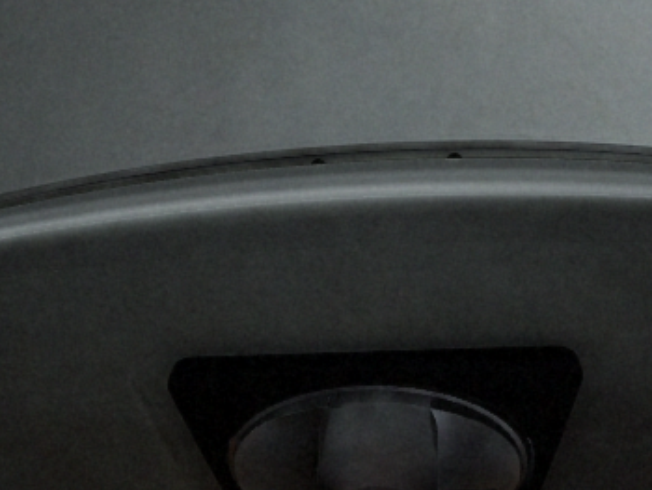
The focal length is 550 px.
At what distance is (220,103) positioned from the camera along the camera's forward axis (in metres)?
0.620

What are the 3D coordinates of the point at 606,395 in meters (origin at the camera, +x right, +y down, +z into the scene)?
(0.063, 0.032, 0.107)

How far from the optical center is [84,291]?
100 millimetres

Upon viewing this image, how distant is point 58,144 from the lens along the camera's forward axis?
2.117ft

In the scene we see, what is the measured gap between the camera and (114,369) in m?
0.114

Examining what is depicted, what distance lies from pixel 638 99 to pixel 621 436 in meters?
0.570

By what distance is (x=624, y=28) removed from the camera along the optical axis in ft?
1.893

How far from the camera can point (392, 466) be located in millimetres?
105

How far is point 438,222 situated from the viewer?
86 millimetres

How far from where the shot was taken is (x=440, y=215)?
0.085 m

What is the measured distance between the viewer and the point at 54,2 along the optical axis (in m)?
0.706

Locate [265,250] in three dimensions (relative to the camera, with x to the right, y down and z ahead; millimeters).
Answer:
(-10, 1, 92)

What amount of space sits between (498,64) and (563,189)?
1.841 feet

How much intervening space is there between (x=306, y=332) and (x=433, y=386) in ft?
0.089

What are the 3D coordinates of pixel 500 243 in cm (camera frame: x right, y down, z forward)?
(2.8, -0.1, 8.7)

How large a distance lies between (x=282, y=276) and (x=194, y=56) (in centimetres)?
61.6
